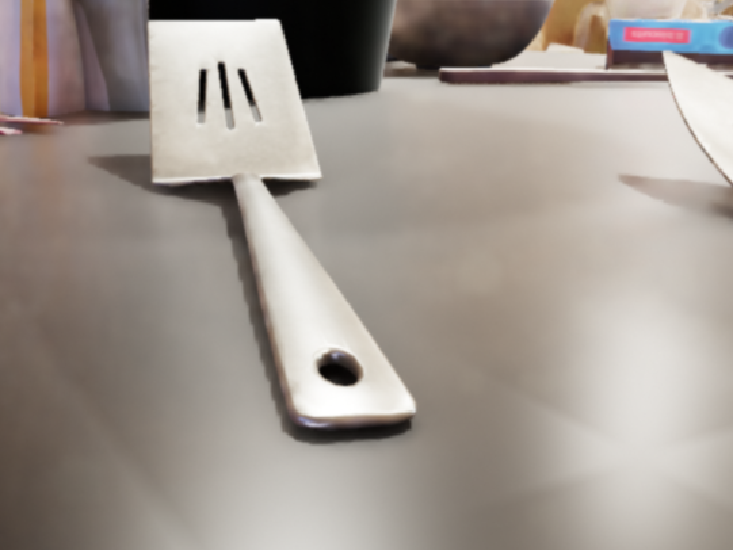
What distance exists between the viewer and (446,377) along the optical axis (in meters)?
0.150

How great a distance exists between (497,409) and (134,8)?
16.23 inches

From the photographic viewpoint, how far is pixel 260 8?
0.537m

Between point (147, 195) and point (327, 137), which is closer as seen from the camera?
point (147, 195)

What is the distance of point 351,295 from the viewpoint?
0.191 m

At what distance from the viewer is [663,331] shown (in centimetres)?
17.2

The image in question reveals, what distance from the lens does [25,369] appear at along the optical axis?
0.494 feet

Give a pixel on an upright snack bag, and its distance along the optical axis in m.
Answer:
(52, 44), 0.469 m

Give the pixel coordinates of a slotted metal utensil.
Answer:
(714,109)

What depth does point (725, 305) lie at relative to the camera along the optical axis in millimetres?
187

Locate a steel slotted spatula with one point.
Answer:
(317, 319)

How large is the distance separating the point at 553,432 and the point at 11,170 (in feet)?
0.860

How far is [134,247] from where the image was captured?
22.8cm

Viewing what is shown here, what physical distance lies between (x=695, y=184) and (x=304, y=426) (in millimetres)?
222

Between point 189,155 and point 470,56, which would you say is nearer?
point 189,155

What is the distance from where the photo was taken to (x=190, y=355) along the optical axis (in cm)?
15.7

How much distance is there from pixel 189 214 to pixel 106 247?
1.56 inches

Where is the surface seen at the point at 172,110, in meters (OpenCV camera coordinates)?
(-0.069, -0.058, 0.325)

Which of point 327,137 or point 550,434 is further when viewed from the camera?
point 327,137

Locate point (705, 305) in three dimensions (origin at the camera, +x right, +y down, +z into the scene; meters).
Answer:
(0.068, 0.006, 0.187)
